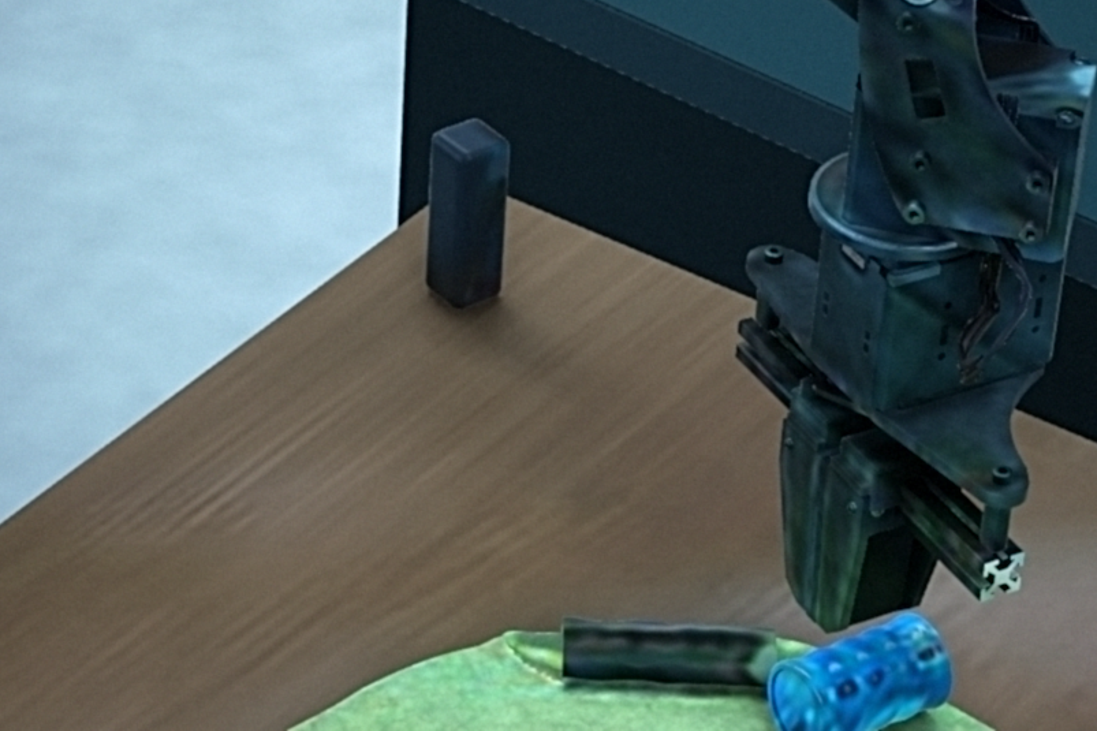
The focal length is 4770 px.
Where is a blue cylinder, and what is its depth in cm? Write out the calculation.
Position in the image: (883, 689)
Edge pixels: (773, 716), (946, 651)
Size in the image = √((946 - 773)² + (716 - 651)²) = 185 px
Actual size ≈ 4.1 cm
Distance = focal length × actual size / size in the image = 4770 × 4.1 / 185 = 105.7 cm
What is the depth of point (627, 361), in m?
1.18
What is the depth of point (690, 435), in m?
1.16
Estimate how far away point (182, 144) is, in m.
2.63
